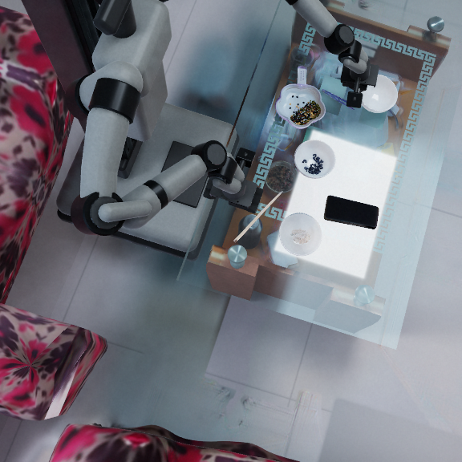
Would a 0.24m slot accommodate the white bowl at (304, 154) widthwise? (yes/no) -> Yes
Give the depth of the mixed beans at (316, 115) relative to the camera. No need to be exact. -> 1.9m
